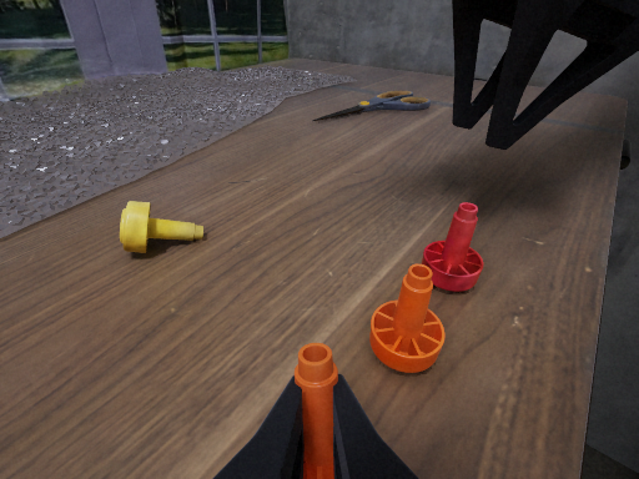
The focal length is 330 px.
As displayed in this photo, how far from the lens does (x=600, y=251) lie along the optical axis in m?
0.23

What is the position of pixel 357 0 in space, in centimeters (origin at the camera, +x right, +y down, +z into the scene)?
(8.6, -54.3, 75.0)

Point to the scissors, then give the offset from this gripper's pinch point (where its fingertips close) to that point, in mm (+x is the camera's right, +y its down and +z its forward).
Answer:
(403, 99), offset (131, -264, 408)

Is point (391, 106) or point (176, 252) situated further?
point (391, 106)

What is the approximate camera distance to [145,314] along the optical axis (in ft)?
0.59

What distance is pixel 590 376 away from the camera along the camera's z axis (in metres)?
0.15

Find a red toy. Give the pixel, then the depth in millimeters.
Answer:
(459, 263), 190 millimeters

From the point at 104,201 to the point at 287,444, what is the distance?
29.0 centimetres

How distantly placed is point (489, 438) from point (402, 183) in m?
0.22

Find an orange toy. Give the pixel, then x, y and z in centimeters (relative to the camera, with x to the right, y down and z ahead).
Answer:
(404, 344), at (4.0, 4.9, 15.3)

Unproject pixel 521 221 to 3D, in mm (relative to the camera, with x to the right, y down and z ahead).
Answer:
(155, -14, 254)

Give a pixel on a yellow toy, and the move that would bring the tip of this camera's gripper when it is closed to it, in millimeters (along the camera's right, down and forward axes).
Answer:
(141, 228), offset (-110, -53, 103)

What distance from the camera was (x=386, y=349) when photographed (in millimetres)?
145

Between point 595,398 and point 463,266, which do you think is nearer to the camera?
point 463,266

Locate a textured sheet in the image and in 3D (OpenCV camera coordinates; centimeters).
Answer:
[116, 132], at (-23.7, -12.5, 38.7)

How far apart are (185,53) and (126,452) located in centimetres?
76.4

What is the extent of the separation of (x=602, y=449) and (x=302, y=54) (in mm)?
1351

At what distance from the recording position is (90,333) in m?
0.17

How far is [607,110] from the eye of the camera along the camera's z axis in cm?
49.4

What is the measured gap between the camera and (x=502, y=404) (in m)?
0.14

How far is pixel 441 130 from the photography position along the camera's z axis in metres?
0.42

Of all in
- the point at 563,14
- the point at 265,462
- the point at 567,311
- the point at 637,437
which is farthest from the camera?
the point at 637,437
